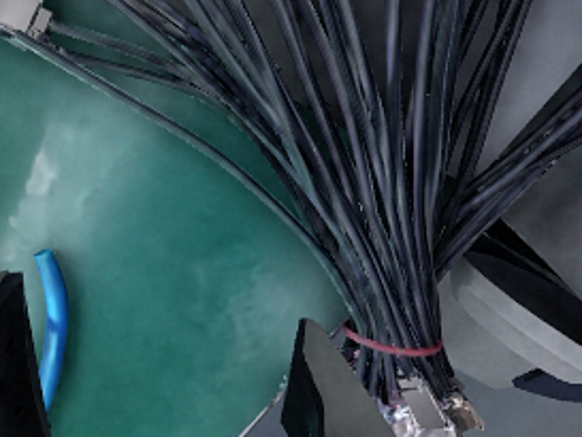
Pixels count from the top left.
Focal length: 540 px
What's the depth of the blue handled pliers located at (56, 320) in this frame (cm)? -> 23.0 centimetres
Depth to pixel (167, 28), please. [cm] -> 19.9 centimetres
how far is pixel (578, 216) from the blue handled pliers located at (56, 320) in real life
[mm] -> 279 millimetres
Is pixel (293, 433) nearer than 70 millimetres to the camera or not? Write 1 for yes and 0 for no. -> 0
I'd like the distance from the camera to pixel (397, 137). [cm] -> 20.7 centimetres
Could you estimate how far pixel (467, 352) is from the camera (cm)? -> 80.6 centimetres
